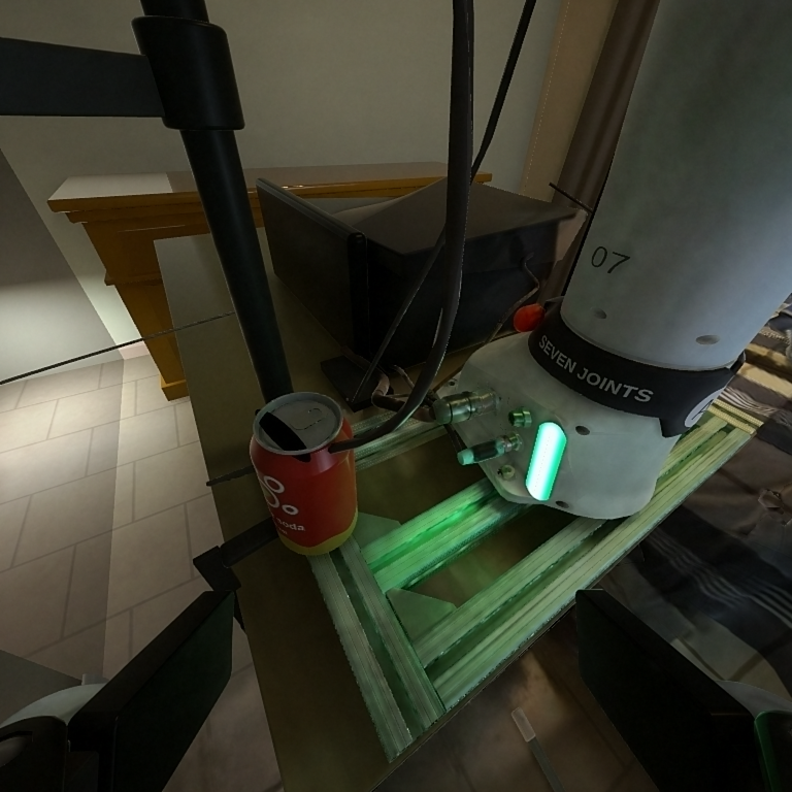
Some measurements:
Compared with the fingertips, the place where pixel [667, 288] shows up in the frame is higher.
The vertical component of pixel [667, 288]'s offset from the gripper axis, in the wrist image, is 11.9 centimeters up.
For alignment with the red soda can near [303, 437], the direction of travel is left.
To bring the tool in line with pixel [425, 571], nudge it right.
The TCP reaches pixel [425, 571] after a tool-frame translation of 2.1 centimeters right, 7.1 centimeters down and 17.5 centimeters forward.
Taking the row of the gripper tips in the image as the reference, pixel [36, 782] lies below it.
